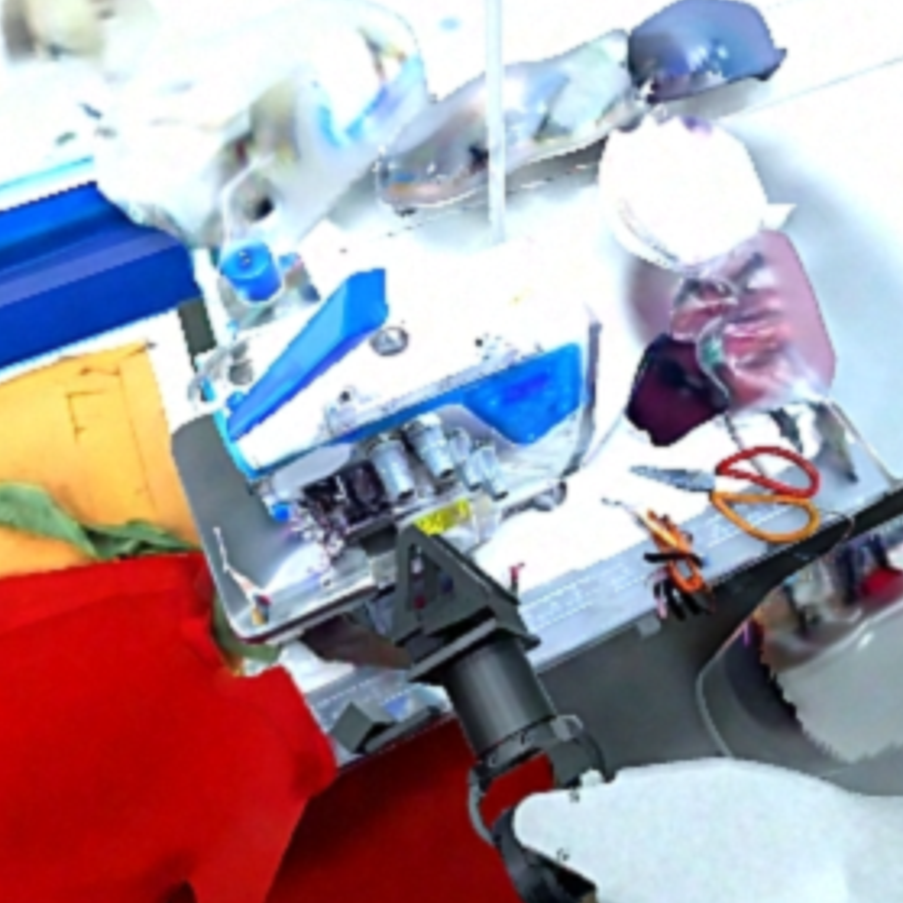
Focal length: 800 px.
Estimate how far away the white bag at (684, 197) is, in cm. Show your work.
Real span ≈ 16.8 cm
Edge pixels: (621, 126), (729, 248)
Apparent span = sqrt((729 - 621)^2 + (248 - 126)^2) = 163 px
Depth = focal length * real span / apparent span = 800 * 16.8 / 163 = 82.5 cm
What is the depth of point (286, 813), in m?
0.62
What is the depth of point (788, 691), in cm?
104.8
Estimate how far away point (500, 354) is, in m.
0.57
